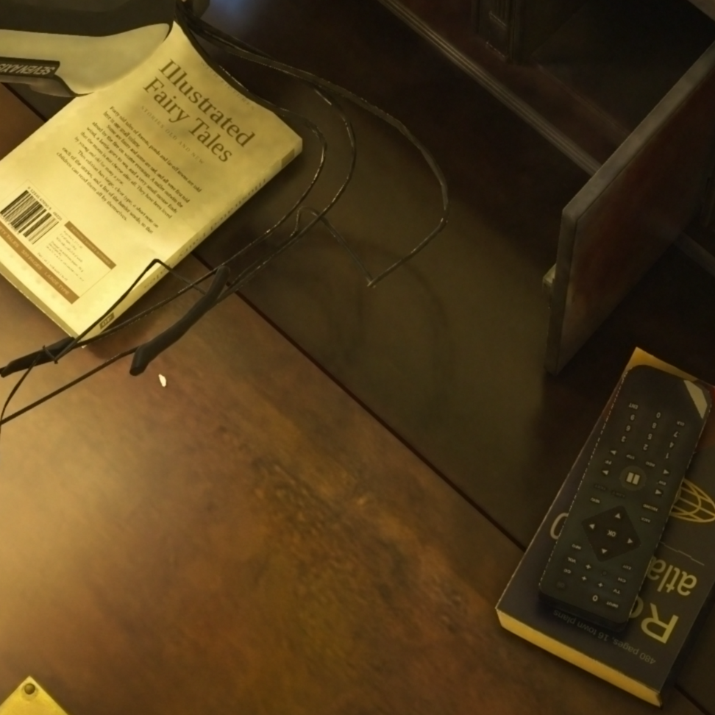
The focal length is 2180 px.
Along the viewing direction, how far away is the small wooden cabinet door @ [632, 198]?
About 1.24m from the camera.
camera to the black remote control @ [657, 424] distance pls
Close to 1.31m.
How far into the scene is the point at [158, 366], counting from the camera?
Estimated at 1.40m.
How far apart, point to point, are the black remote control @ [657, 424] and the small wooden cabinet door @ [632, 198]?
My estimate is 0.15m.
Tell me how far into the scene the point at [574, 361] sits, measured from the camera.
The point at [574, 361] sits about 1.38m away.
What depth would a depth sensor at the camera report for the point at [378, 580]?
The point at [378, 580] sits about 1.34m away.
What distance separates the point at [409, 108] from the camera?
1.46m or so.
